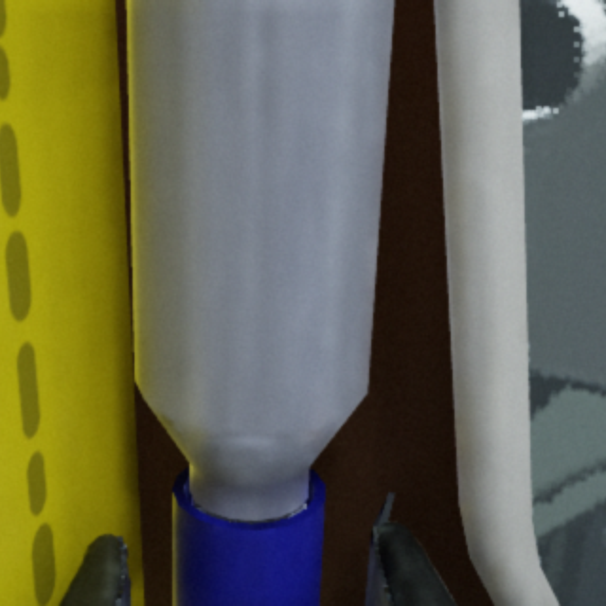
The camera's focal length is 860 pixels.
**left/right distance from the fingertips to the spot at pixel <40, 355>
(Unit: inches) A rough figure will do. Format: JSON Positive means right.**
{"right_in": -1}

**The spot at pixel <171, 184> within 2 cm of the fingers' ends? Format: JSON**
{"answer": false}

